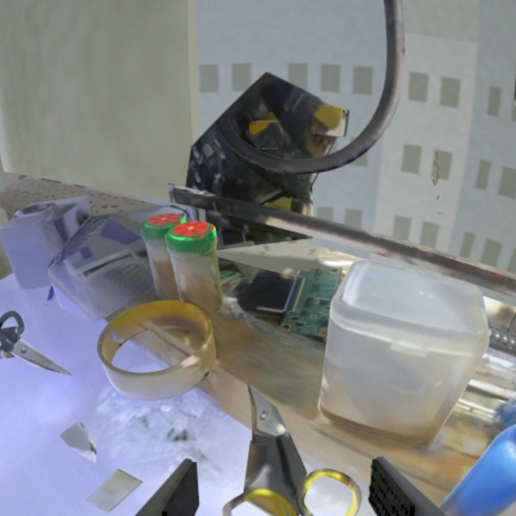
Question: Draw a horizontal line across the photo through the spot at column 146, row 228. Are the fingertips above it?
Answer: no

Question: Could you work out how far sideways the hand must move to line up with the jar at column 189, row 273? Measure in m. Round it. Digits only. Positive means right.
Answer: -0.07

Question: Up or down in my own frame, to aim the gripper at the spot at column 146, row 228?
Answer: up

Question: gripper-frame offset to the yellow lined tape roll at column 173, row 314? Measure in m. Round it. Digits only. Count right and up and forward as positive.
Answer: [-0.09, 0.09, 0.11]

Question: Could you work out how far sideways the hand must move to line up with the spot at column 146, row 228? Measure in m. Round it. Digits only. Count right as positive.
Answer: -0.11

